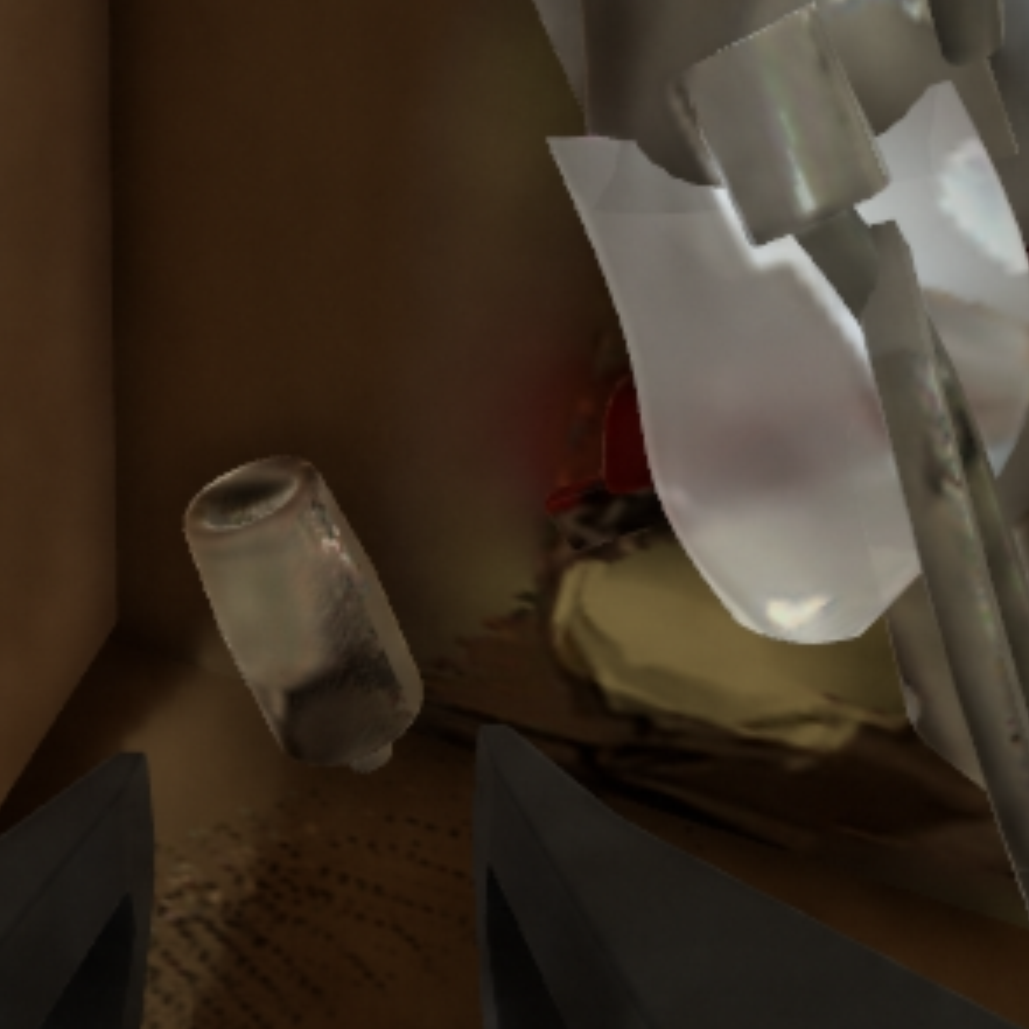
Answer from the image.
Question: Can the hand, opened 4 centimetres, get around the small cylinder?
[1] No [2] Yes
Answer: [2] Yes

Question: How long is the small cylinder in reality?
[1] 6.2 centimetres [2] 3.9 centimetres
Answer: [2] 3.9 centimetres

